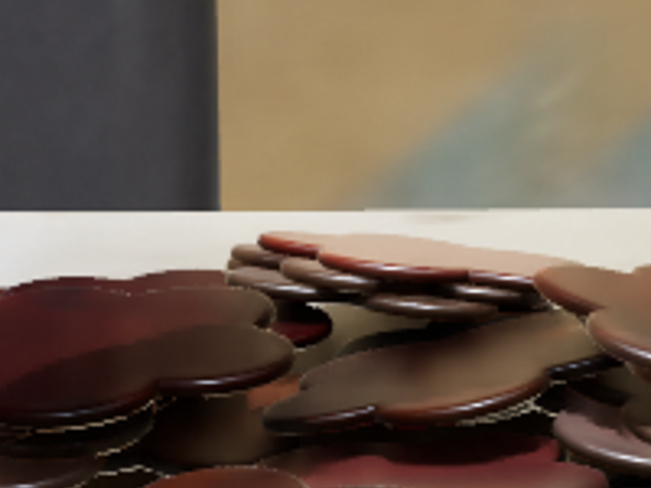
Relative to the camera, the spot at pixel (411, 466) sits at a depth of 22.9 centimetres.
From where the picture was taken, the spot at pixel (226, 183) is about 94.3 centimetres away.
The actual distance between the spot at pixel (226, 183) and the spot at pixel (535, 34) is close to 14.2 centimetres.
From where the picture was taken, the spot at pixel (307, 339) is about 26.2 centimetres away.
The depth of the spot at pixel (535, 34) is 94.4 centimetres.
